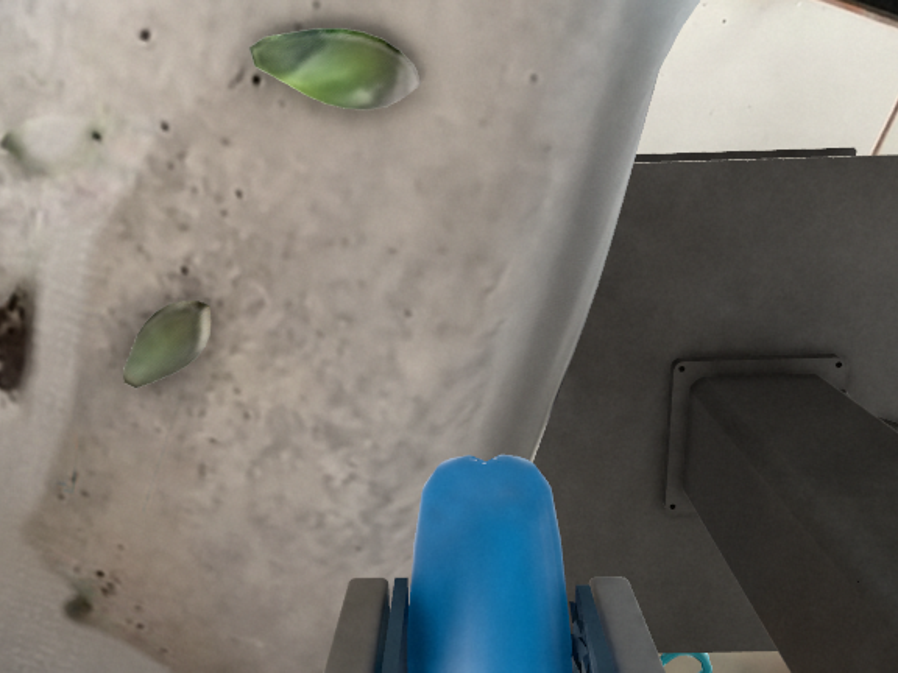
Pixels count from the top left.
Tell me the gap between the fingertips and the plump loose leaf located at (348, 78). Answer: 11.5 centimeters
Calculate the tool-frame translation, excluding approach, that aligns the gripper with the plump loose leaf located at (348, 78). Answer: left 2.9 centimeters; up 8.5 centimeters
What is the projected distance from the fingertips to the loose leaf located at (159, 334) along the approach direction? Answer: 7.5 centimeters
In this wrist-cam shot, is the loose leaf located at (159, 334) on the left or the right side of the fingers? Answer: left
